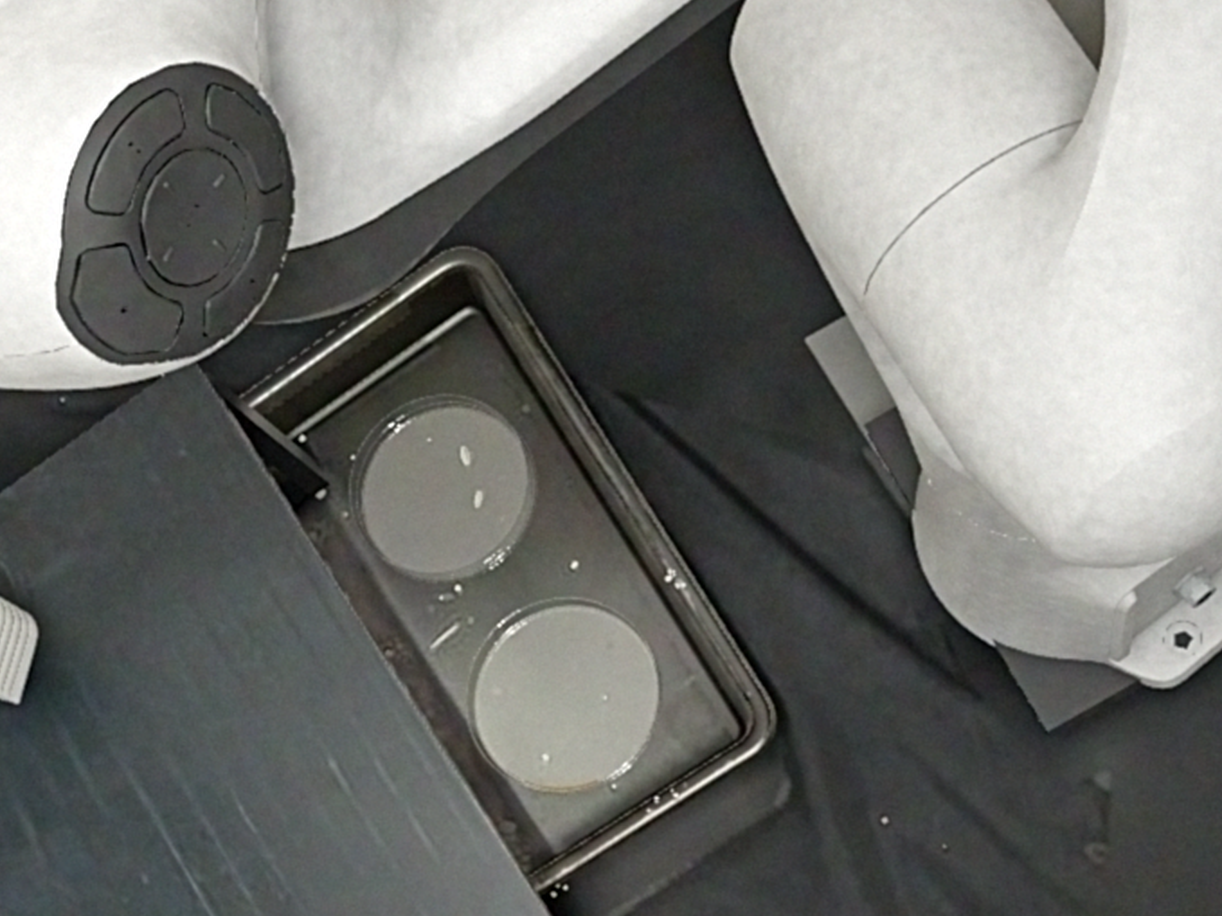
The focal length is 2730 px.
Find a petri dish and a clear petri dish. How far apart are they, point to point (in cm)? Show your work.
Petri dish: pixel (585, 664), depth: about 130.3 cm
Clear petri dish: pixel (409, 454), depth: about 135.1 cm
Gap in the image plane: about 13.5 cm
Depth gap = 135.1 - 130.3 = 4.8 cm
Total distance = sqrt(gap in the image plane^2 + depth gap^2) = sqrt(13.5^2 + 4.8^2) = 14.3 cm
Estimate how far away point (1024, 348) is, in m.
0.870
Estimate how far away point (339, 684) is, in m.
1.177
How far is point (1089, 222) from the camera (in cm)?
84.7
